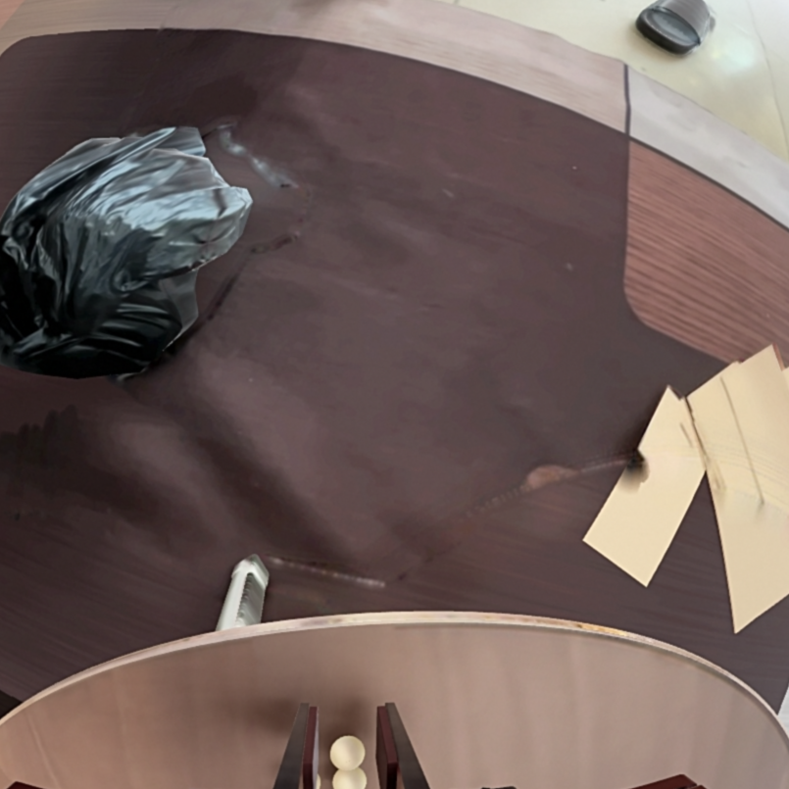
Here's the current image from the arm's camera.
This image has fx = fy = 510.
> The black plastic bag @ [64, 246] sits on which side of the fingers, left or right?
Left.
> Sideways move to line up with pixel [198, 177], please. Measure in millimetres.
130mm left.
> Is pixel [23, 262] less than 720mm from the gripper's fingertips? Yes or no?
Yes.
